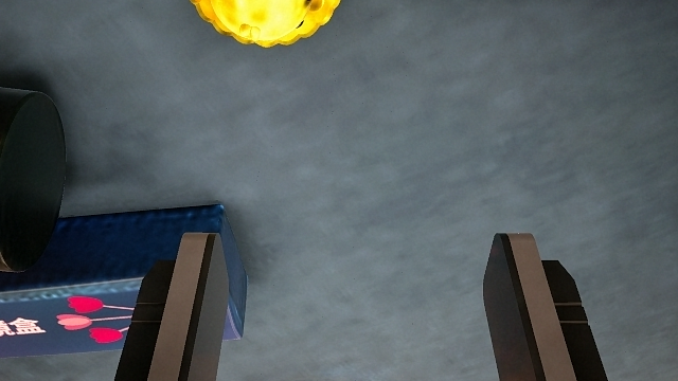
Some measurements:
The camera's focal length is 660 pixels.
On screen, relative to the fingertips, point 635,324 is lower.
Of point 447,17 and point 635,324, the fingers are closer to point 447,17.
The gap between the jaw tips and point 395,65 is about 4.9 in.
